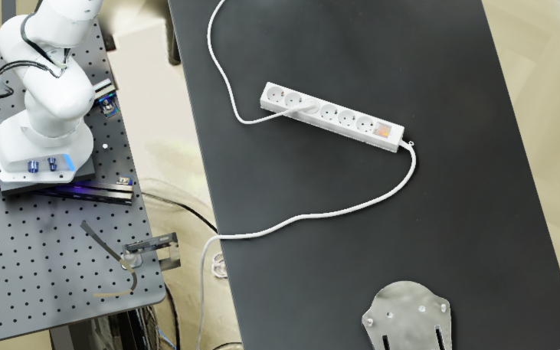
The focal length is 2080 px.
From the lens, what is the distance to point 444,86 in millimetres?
4642

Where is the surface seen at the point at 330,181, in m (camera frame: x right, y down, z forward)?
(0.110, 0.013, 4.540)

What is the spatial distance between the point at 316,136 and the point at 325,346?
1.621 feet

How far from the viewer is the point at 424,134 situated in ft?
15.059

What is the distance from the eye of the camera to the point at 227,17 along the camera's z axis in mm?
4718

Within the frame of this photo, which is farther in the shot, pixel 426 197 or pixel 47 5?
pixel 426 197

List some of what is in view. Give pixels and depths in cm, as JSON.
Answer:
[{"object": "white power strip cable", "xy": [411, 152], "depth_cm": 455.1}, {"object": "mounting plate", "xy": [422, 316], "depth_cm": 438.0}]

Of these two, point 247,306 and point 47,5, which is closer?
point 47,5

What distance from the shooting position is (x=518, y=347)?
14.346 feet

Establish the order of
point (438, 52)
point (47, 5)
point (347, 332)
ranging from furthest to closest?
point (438, 52) → point (347, 332) → point (47, 5)

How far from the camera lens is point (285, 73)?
4.656m

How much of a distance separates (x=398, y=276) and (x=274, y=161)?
38.0 cm

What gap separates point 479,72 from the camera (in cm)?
465.8

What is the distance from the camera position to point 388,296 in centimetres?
440.0

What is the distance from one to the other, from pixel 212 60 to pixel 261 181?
32.1 cm

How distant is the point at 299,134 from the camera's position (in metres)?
4.589

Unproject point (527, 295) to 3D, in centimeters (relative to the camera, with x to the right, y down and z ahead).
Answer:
(52.6, 25.6, 442.4)

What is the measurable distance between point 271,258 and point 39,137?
1.839ft
